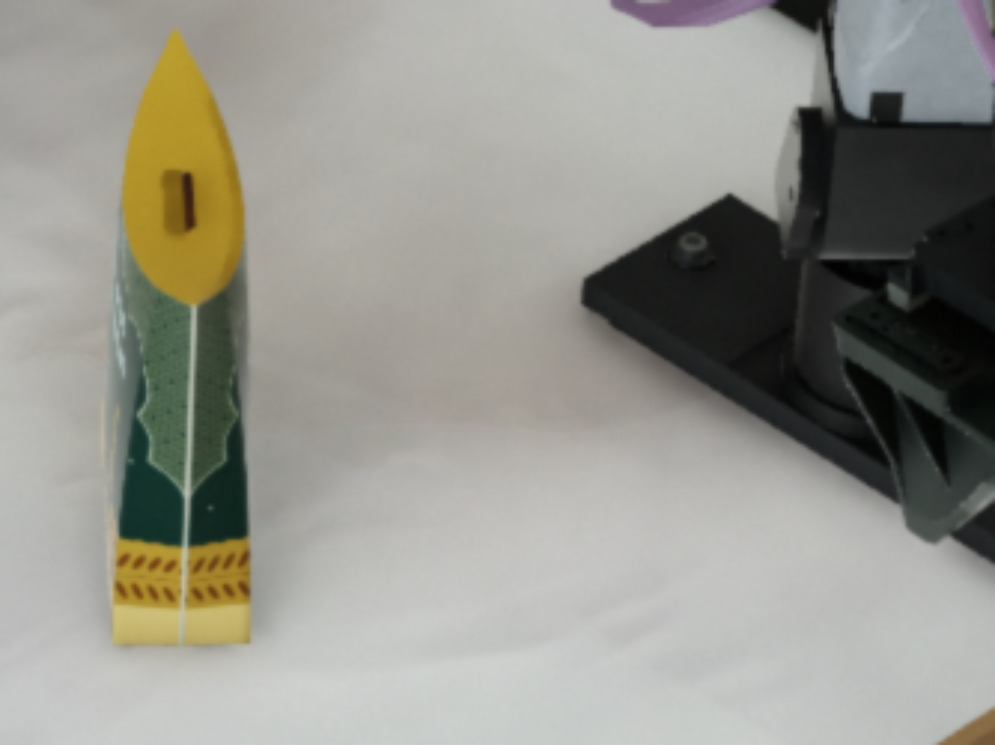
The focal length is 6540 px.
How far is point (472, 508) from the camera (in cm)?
213.0
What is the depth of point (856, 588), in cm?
211.4
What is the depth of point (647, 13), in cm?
210.1
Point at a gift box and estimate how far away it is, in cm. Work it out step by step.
Pixel: (162, 227)
Endpoints: (175, 29), (175, 646)
Size in the image = 646 - 29 = 617 px
Actual size ≈ 19.4 cm
Depth = focal length × actual size / size in the image = 6540 × 19.4 / 617 = 205.6 cm
